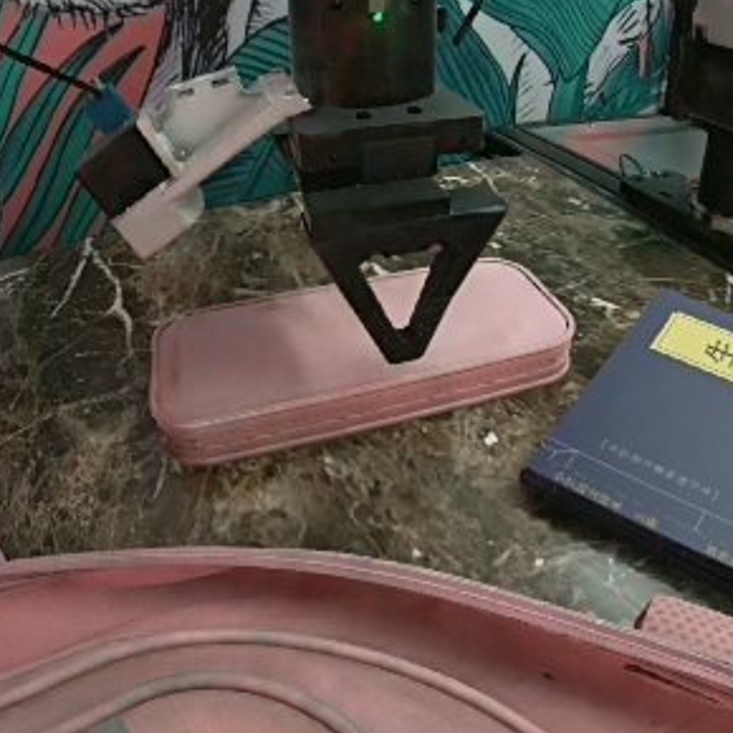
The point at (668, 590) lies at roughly 19.1 cm from the camera.
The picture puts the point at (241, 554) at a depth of 16.8 cm.
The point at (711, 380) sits 23.5 cm from the camera.
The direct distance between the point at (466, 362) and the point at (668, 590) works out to 12.8 cm.
